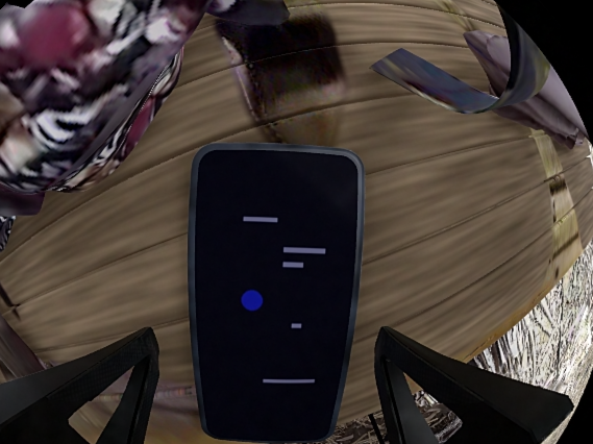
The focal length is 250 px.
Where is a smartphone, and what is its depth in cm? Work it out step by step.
Pixel: (296, 244)
Opposite edges: (187, 292), (359, 292)
Span in pixels = 359 - 187 = 172 px
Real span ≈ 7.9 cm
Distance from the camera = focal length × real span / span in pixels = 250 × 7.9 / 172 = 11.5 cm
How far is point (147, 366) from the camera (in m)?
0.084
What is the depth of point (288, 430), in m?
0.113
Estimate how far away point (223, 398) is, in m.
0.111
